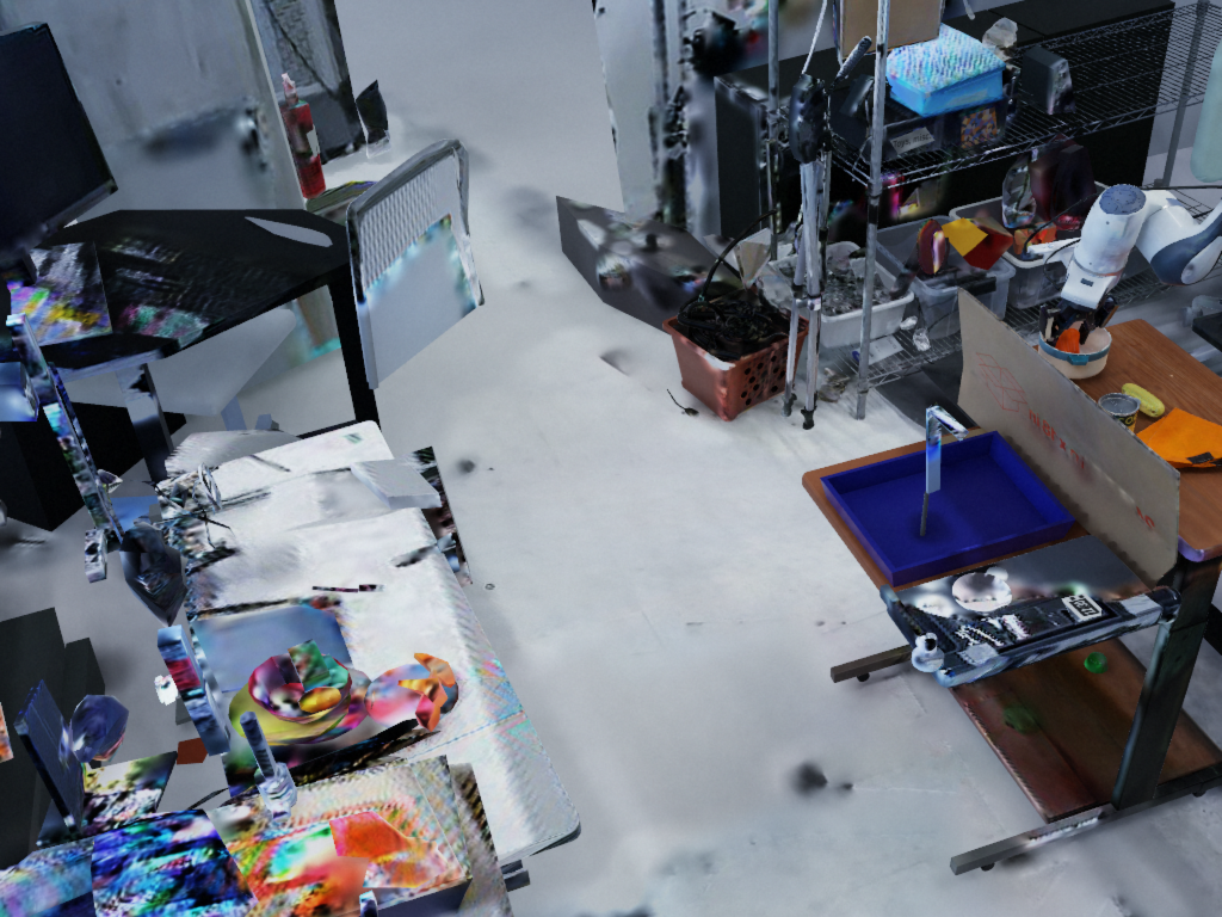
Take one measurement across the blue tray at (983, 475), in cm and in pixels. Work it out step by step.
True size ~ 35.5 cm
Edge pixels: (853, 533), (1040, 480)
Size in the image = sqrt((1040 - 853)**2 + (533 - 480)**2) = 194 px
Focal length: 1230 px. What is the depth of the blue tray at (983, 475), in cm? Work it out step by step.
Depth = focal length * true size / size in the image = 1230 * 35.5 / 194 = 225.1 cm
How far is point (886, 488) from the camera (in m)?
2.23
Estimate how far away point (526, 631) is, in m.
2.93
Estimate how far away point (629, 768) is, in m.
2.59
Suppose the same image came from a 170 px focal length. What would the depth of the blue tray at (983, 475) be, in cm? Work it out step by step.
Depth = focal length * true size / size in the image = 170 * 35.5 / 194 = 31.1 cm
